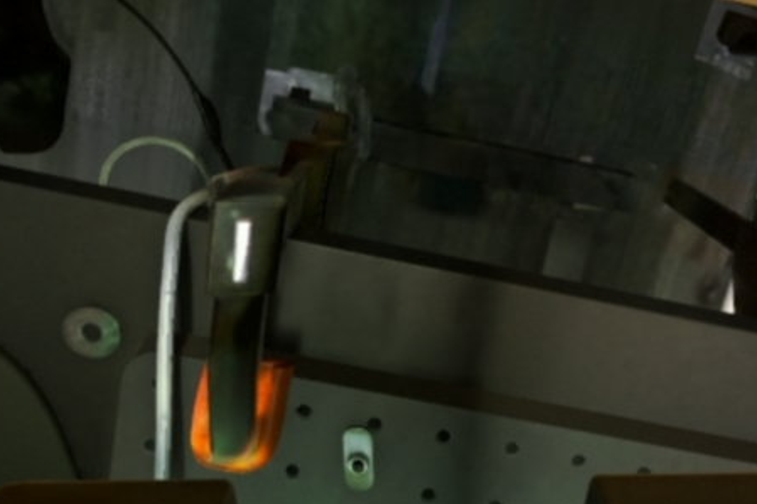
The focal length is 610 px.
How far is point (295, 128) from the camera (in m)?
0.947
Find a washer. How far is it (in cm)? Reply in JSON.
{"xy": [110, 329], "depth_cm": 21.6}
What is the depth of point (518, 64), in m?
1.033
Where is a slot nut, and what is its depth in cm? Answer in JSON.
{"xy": [359, 447], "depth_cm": 21.6}
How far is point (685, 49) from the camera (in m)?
1.034
